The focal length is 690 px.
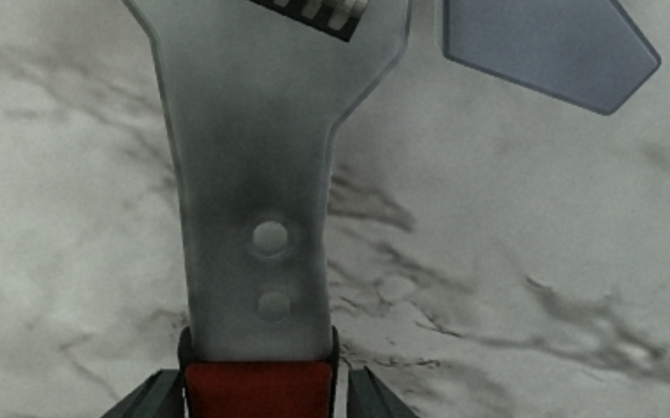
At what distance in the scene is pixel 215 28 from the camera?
0.307 feet

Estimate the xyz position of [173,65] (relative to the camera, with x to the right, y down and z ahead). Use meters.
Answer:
(-0.023, -0.021, 0.096)

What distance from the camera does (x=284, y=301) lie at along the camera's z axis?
0.410 feet

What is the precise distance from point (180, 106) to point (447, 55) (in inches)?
1.56

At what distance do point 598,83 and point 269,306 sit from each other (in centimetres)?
6.6

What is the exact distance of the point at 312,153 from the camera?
10.5 cm

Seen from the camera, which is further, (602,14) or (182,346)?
(182,346)

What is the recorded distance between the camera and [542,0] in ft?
0.316

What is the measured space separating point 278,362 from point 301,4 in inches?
2.61

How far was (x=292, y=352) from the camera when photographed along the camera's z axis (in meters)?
0.125

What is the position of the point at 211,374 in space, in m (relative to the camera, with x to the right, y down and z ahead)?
(-0.022, 0.030, 0.124)

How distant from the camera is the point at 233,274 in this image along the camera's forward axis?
4.55 inches

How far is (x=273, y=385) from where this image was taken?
0.410 feet

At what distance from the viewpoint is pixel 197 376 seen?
124mm

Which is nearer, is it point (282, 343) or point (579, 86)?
point (579, 86)
